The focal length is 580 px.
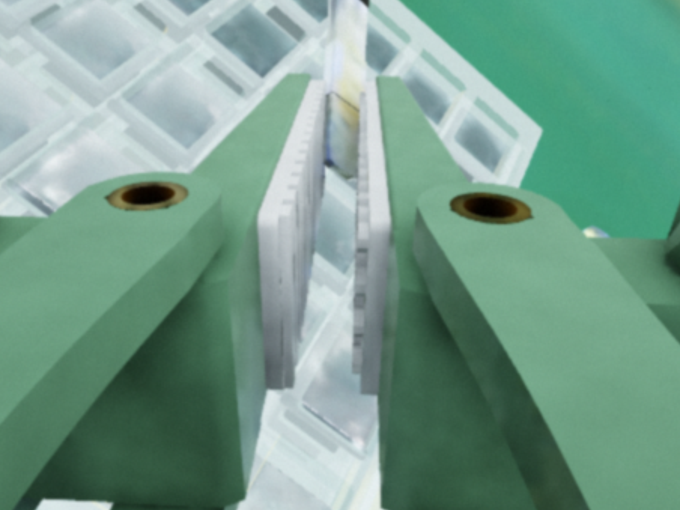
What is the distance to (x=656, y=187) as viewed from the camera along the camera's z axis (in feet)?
1.212

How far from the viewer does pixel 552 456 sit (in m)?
0.023

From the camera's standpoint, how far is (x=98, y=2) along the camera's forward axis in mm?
171

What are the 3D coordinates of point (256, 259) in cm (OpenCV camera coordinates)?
(-0.8, 0.1, 5.6)

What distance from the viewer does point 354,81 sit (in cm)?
12.0

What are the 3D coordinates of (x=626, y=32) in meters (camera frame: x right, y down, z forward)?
(0.215, -0.166, 0.446)

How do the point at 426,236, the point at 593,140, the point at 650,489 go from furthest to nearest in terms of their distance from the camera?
1. the point at 593,140
2. the point at 426,236
3. the point at 650,489

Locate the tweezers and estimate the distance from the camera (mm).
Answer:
[340,35], 123 mm

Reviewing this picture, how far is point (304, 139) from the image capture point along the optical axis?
7.9 cm

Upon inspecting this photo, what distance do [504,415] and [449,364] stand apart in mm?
16

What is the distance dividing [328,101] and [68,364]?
0.095 metres

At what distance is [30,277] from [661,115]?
46.3cm

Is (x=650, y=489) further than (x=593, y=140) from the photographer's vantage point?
No

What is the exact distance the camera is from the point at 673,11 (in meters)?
0.510

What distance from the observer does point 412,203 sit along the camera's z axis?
0.057 meters

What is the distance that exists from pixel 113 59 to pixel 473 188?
0.148 metres

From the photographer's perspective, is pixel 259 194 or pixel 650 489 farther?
pixel 259 194

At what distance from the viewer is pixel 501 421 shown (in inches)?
1.13
